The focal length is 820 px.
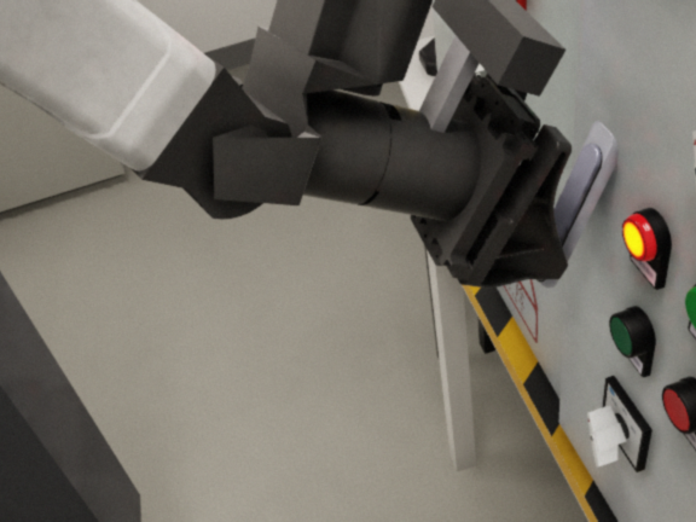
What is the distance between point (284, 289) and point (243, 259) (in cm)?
16.8

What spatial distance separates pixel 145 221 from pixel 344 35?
6.454 ft

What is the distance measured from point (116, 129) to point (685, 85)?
0.26 m

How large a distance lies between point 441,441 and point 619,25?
1.29 metres

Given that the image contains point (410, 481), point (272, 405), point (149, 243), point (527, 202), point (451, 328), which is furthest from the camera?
point (149, 243)

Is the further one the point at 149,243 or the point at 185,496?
the point at 149,243

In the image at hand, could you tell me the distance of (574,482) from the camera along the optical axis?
2.330 ft

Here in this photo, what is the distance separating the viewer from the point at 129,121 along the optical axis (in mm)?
322

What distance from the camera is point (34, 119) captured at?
2178mm

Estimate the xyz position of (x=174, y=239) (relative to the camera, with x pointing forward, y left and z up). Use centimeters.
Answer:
(219.3, 46.4, 5.7)

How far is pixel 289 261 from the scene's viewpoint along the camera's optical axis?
2.06 metres

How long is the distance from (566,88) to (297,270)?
5.006 ft

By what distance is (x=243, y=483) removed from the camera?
5.324ft

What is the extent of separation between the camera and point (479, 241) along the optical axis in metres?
0.46

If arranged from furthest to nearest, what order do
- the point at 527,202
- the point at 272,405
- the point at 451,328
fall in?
the point at 272,405
the point at 451,328
the point at 527,202

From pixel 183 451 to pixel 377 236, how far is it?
2.391 ft

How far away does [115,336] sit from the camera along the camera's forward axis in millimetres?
1968

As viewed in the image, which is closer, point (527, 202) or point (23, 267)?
point (527, 202)

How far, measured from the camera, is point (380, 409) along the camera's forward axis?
1703mm

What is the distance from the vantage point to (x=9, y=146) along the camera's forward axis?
2206 mm

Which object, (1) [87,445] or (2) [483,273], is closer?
(2) [483,273]

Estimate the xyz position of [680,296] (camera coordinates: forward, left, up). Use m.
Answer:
(0.452, -0.183, -0.020)

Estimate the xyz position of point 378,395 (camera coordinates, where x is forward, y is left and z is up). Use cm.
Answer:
(172.7, -6.5, -28.4)
